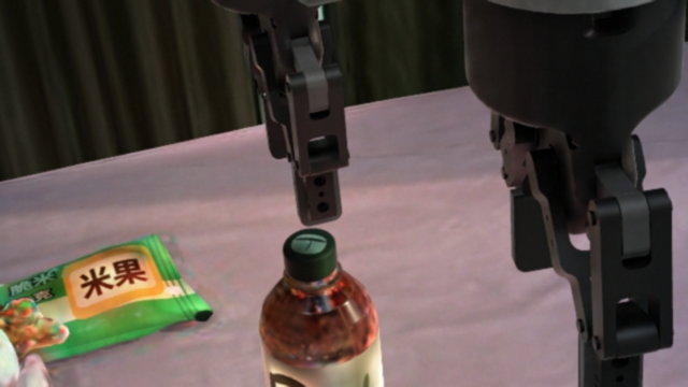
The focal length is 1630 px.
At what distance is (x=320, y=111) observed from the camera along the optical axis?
774 mm

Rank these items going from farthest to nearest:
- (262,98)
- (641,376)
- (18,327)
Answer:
(18,327) > (262,98) > (641,376)

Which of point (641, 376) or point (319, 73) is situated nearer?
point (641, 376)

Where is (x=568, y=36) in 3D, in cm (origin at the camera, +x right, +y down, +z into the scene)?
(7.1, -5.0, 52.0)

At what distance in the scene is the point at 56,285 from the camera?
44.85 inches

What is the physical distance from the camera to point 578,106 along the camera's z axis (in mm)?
534

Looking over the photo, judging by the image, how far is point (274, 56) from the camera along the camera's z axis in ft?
2.597

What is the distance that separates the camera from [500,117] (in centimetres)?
64.8

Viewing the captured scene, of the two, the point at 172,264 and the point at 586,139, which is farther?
the point at 172,264

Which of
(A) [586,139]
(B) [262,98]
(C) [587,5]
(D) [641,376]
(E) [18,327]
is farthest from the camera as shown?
(E) [18,327]

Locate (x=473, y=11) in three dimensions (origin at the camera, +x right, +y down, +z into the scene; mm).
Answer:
(43, -60, 541)

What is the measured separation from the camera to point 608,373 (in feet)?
1.882

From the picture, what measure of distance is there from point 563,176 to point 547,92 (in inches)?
1.60

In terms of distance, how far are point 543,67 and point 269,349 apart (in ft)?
1.350

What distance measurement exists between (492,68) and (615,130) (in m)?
0.046

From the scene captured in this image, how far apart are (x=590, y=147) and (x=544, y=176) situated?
0.028 metres

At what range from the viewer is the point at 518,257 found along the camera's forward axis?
2.180ft

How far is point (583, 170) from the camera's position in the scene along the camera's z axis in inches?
21.49

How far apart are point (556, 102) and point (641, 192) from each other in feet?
0.133

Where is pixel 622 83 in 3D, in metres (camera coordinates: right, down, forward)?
(0.091, -0.036, 0.532)

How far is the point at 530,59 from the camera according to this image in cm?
53.0

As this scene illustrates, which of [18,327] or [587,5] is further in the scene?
[18,327]

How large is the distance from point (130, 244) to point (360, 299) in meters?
0.328
